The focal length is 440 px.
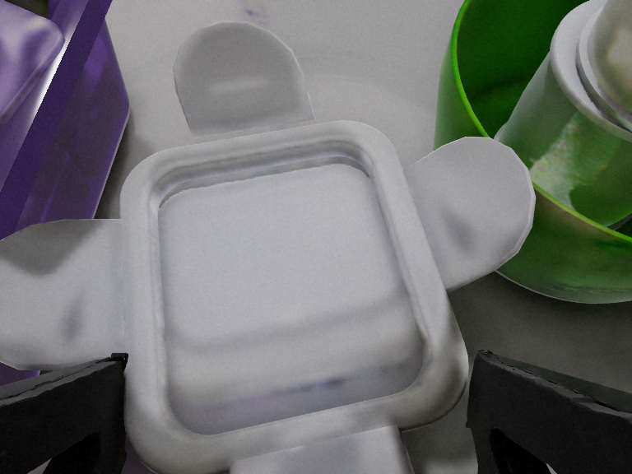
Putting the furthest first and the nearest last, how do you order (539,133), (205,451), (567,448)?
(539,133) → (205,451) → (567,448)

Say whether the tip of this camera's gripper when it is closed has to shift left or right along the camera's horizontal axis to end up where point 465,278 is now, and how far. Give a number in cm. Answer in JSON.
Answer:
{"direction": "right", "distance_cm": 3.2}

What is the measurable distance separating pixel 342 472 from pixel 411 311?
0.033 m

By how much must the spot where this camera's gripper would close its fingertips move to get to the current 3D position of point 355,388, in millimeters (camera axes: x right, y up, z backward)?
(11, -1, -1)

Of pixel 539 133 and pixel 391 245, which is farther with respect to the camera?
pixel 539 133

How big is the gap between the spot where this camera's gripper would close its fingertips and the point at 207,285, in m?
0.028

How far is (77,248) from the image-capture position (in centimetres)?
8.6

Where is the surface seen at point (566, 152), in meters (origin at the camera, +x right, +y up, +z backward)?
(0.063, 0.021, -0.112)

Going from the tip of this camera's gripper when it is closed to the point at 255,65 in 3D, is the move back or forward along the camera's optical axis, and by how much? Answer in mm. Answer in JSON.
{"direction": "forward", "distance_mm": 19}

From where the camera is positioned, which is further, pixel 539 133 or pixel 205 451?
pixel 539 133

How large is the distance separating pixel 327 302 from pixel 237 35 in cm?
6.1

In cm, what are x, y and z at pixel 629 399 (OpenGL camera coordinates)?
(3.4, -1.8, -4.8)

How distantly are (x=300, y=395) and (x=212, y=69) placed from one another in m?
0.072

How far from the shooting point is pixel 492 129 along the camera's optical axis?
0.504ft

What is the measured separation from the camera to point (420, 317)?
85mm

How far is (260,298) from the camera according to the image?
0.090m

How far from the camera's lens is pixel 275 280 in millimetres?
92

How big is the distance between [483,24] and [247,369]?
120 millimetres

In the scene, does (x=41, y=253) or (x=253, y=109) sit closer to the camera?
(x=41, y=253)

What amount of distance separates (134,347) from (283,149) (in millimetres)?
52

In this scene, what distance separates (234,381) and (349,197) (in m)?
0.046

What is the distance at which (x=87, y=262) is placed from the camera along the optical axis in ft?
0.279

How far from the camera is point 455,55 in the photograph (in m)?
0.106

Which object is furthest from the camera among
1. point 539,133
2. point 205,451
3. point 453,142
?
point 539,133

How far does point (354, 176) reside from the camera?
0.103 m

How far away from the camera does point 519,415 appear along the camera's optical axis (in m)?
0.060

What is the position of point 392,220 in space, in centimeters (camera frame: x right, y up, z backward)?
(1.6, 0.4, -9.3)
